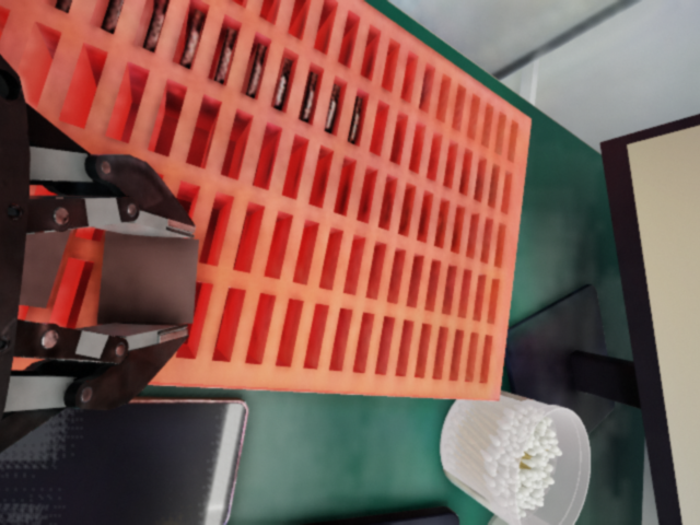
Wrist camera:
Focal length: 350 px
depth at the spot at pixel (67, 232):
152 mm
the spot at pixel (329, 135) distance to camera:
221 mm
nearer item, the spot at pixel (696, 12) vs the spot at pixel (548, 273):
The spot at pixel (548, 273)
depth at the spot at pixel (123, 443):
197 mm
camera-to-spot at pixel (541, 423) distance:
304 mm
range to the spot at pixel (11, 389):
86 mm
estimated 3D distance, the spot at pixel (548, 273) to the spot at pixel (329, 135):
329 mm
